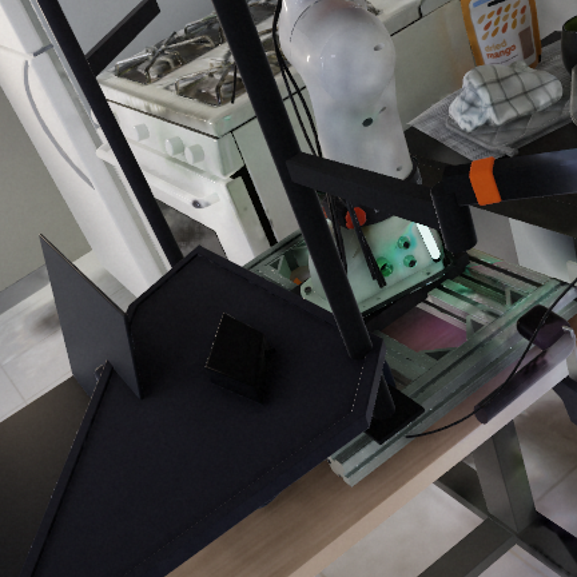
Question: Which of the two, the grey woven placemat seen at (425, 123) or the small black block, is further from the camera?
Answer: The grey woven placemat

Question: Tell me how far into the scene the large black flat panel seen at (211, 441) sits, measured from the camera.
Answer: 0.90 metres

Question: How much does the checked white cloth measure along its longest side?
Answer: 0.19 metres

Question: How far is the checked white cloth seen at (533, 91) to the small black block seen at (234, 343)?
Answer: 0.85 metres

